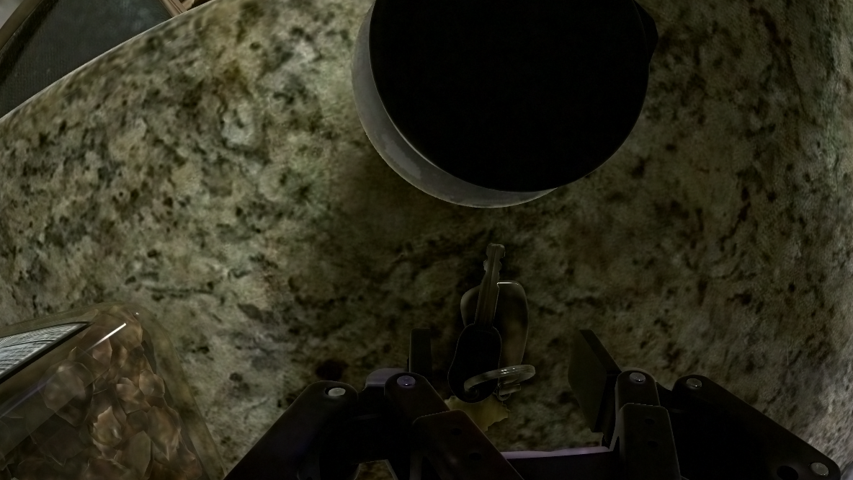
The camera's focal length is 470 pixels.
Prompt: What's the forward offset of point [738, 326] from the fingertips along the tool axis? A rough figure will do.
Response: Roughly 1cm

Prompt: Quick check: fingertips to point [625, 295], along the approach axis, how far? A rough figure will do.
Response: Roughly 1cm

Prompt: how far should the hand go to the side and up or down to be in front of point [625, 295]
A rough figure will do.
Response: Right by 5cm, up by 2cm

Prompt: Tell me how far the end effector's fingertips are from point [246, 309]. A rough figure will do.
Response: Roughly 10cm

